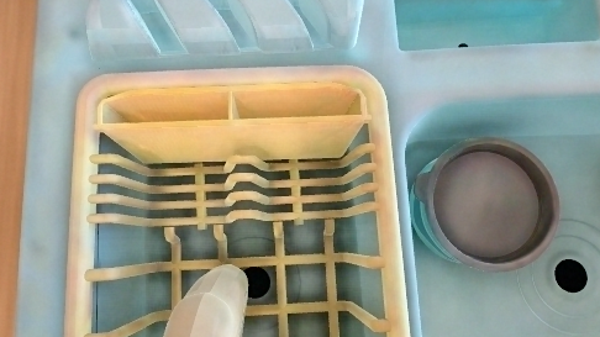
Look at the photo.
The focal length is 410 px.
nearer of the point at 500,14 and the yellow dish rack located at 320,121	The yellow dish rack located at 320,121
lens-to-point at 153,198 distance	22 cm
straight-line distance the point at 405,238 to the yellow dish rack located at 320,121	6 cm
